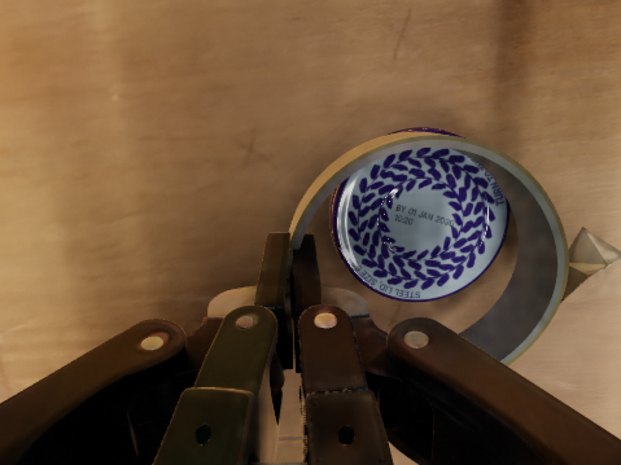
How much further away from here is point (371, 35) than point (160, 327) (inches)?
2.3 in
What is the distance between the camera and point (280, 209) (inches)?
6.3 in
what is distance of the tape roll at (563, 268) to the camera
In inches, please.
4.8 in
